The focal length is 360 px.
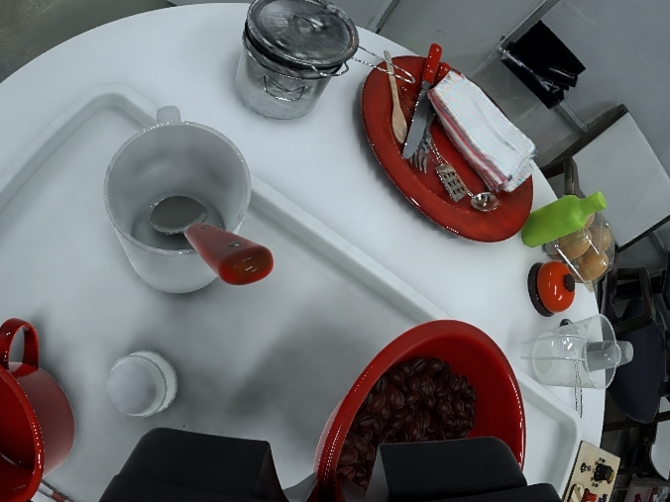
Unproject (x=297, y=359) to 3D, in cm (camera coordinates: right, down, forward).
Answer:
(-2.9, 8.4, 26.8)

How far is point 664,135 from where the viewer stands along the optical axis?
29.93 inches

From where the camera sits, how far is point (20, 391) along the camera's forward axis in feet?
0.404

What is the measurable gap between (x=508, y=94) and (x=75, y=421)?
1321 mm

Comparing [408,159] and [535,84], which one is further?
[535,84]

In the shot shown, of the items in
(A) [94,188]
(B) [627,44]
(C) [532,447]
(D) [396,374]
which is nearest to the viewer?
(D) [396,374]

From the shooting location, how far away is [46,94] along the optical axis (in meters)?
0.247

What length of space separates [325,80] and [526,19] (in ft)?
3.064

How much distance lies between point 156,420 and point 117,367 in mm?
82

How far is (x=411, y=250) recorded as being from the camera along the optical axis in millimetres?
343

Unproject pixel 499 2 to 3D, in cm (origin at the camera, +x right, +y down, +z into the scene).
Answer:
(48.4, -73.7, 80.6)

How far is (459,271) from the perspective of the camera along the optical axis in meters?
0.358

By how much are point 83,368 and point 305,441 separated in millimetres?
176

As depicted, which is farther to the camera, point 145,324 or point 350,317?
point 350,317

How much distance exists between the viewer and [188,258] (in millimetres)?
173

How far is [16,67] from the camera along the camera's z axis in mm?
868

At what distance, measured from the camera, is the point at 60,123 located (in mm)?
221
